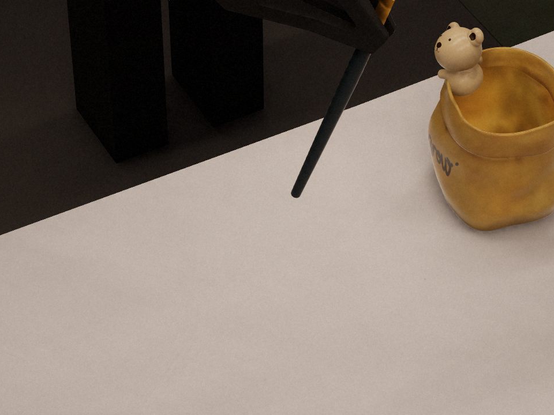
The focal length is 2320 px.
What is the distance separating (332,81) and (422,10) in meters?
0.130

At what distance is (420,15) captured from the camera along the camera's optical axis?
213.2 centimetres

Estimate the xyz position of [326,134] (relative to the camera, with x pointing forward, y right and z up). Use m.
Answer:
(1.155, 0.025, 0.036)

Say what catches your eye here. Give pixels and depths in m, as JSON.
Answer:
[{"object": "makeup brush", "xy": [355, 65], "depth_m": 1.120}, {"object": "mustard yellow holder", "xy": [493, 172], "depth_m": 1.292}]

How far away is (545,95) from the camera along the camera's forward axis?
132.7 cm

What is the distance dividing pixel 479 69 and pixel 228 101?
0.723 m

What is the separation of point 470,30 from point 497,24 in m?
1.226

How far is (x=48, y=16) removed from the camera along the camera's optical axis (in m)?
2.134

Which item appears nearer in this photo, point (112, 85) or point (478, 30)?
point (478, 30)

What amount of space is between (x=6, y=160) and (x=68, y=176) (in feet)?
0.192

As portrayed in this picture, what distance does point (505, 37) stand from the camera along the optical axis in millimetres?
2496

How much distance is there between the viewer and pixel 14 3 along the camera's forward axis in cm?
214.8

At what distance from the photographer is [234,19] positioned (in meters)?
1.954

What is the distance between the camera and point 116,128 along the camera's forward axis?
6.450ft

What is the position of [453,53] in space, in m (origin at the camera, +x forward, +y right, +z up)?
(1.294, 0.099, 0.086)

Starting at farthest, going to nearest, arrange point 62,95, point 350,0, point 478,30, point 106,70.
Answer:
point 62,95 > point 106,70 > point 478,30 > point 350,0

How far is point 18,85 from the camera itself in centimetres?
206.7

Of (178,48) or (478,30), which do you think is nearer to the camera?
(478,30)
